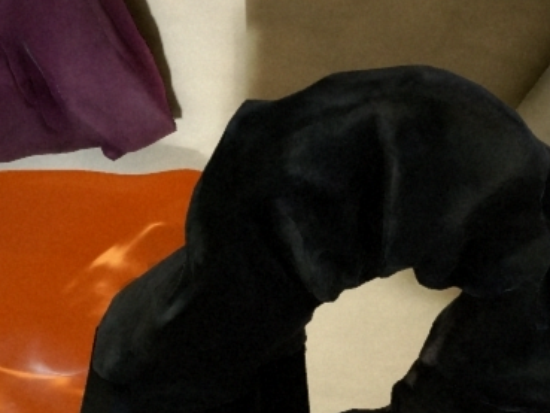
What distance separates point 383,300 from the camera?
10.38 inches

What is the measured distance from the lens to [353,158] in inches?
4.51

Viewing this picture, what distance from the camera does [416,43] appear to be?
22.6 centimetres

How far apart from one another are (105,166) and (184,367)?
120mm

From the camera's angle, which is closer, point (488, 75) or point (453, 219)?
point (453, 219)

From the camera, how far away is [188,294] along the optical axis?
11.8 centimetres

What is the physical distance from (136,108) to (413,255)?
0.402 feet

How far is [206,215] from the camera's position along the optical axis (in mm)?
117

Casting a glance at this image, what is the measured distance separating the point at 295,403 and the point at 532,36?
140mm

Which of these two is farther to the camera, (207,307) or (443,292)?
(443,292)

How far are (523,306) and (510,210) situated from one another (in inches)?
0.67

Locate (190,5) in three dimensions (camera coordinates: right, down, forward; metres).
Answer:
(-0.022, -0.052, 0.218)

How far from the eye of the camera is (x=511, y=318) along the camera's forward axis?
12.8cm

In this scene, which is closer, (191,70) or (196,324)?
(196,324)

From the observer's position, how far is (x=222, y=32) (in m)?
0.22

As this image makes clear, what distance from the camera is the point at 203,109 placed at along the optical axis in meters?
0.23

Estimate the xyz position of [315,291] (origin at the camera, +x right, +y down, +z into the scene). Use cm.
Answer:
(0.6, 1.2, 12.2)
